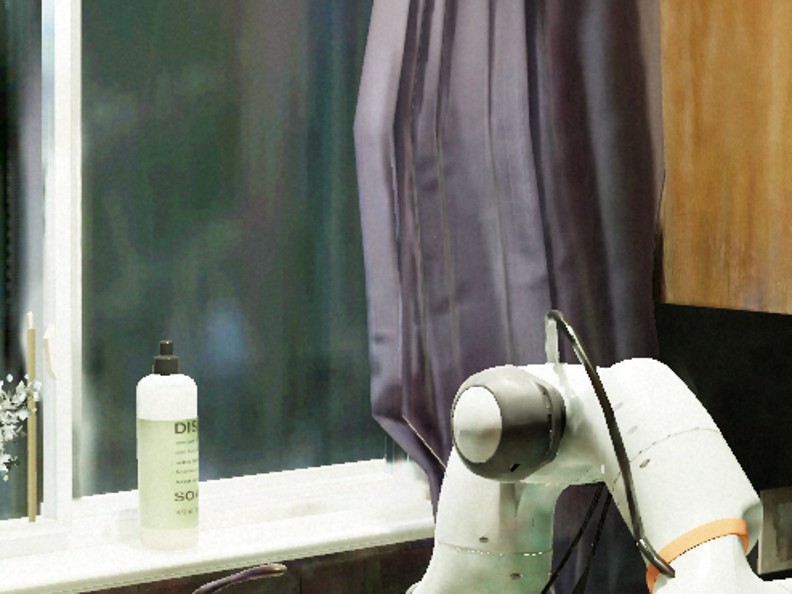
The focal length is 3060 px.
Jaw opening for the soap bottle near (169, 484)? Answer in a sentence.
That'd be about 0.06 meters.
Estimate the physical length of the soap bottle near (169, 484) from the picture. Tell me briefly.
Best guess, 0.18 meters.
Looking at this photo, what's the depth of the soap bottle near (169, 484)? Tell me briefly.
Around 3.13 meters.
